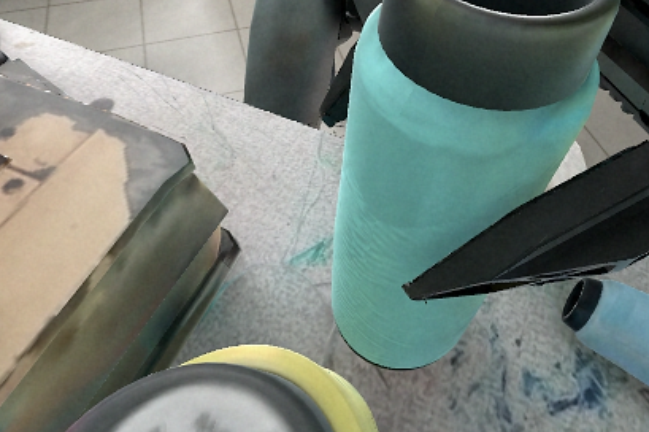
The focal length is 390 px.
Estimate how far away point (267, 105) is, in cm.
44.8
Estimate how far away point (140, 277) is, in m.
0.161
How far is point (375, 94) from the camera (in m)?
0.067
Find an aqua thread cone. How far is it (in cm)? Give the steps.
Location: (430, 180)
Endpoints: (349, 98), (551, 179)
Span in the image = √((551 - 349)² + (179 - 98)²) = 218 px
Real span ≈ 4.2 cm
Distance = focal length × real span / span in the image = 390 × 4.2 / 218 = 7.5 cm
